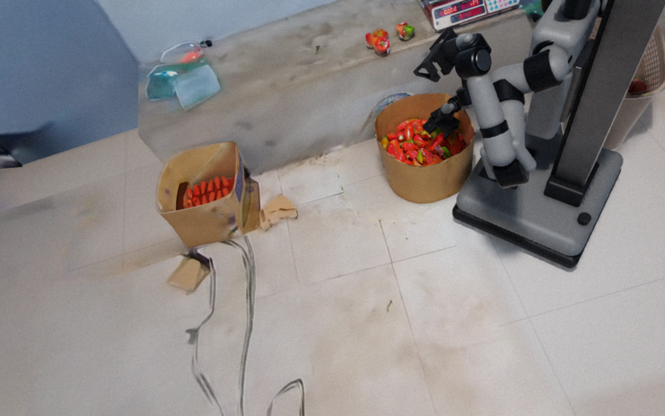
Is it the green plastic bag @ (160,86) or the spot at (607,103) that's farther from the camera? Answer: the green plastic bag @ (160,86)
the clear bag @ (192,53) vs the spot at (562,148), which is further away Answer: the clear bag @ (192,53)
Which one is closer up, the spot at (506,226) or the cardboard box @ (203,223)? Answer: the spot at (506,226)
